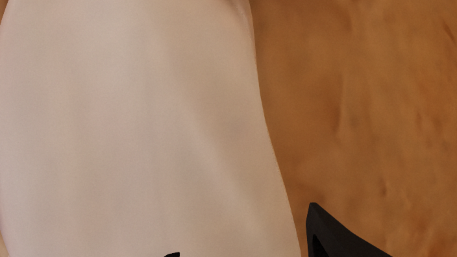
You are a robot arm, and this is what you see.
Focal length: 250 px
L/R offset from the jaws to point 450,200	0.141 metres to the right
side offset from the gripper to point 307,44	0.027 metres to the right
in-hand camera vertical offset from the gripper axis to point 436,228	0.034 metres down
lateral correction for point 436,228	0.131 metres to the right
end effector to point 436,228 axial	0.010 metres
